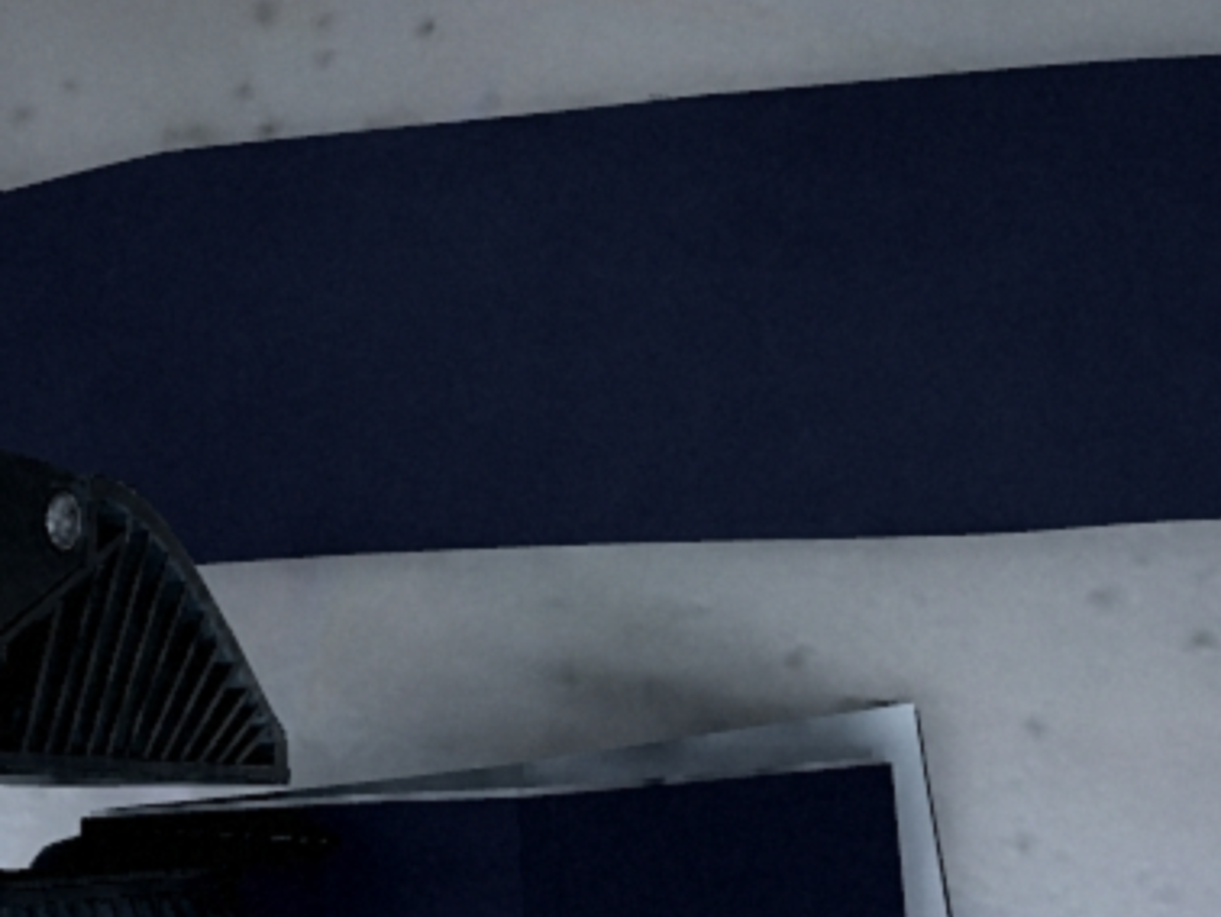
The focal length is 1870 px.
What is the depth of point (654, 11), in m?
0.247
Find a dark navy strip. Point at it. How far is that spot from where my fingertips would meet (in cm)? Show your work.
Where the fingertips would meet: at (167, 883), depth ≈ 18.8 cm
Dark navy strip: at (1206, 318), depth ≈ 22.7 cm
Ahead = object depth − fingertip depth = 22.7 − 18.8 = 3.9 cm
Right of the fingertips ≈ 11.2 cm
Down from the fingertips ≈ -5.9 cm
Straight-line distance = √(ahead² + right² + down²) = √(3.9² + 11.2² + (-5.9)²) = 13.2 cm
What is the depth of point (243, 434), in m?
0.241
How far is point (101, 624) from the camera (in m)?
0.154
